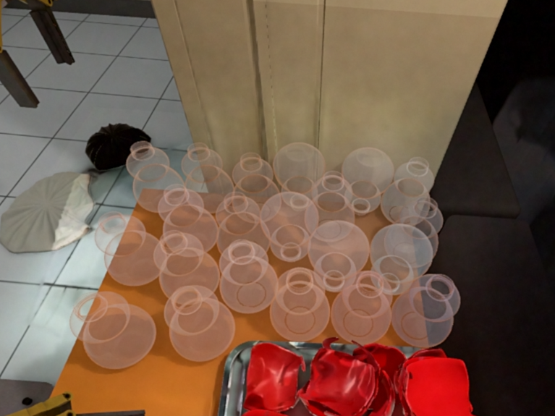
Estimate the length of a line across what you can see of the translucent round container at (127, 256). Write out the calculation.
Actual size ≈ 12.4 cm
Edges: (126, 214), (128, 285)
Apparent size = √((128 − 126)² + (285 − 214)²) = 71 px
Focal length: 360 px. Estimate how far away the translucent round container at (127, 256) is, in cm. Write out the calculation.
Depth = focal length × actual size / apparent size = 360 × 12.4 / 71 = 62.9 cm
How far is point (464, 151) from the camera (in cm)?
95.3
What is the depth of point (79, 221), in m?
1.076
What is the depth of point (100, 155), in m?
1.221
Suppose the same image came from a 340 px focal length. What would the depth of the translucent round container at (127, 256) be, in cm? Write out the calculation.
Depth = focal length × actual size / apparent size = 340 × 12.4 / 71 = 59.4 cm
